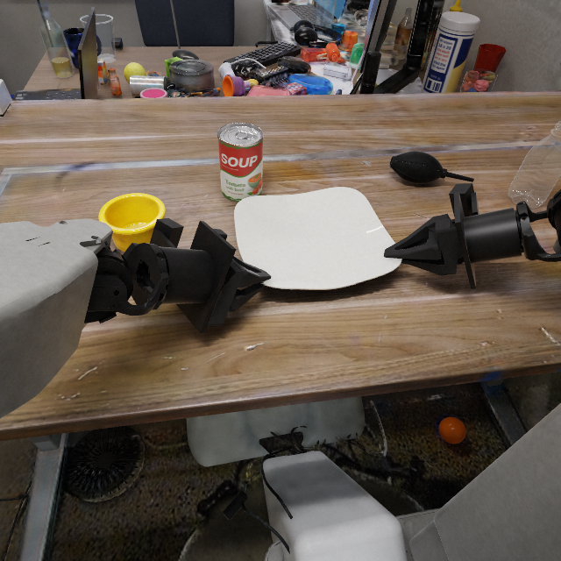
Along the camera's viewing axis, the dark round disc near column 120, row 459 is 119.7 centimetres out.
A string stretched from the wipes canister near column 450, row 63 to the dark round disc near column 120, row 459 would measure 151.7 centimetres.
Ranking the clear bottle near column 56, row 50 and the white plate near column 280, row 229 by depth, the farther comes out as the clear bottle.
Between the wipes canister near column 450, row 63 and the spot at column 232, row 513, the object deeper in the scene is the wipes canister near column 450, row 63.
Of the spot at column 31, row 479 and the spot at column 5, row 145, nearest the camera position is the spot at column 5, row 145.
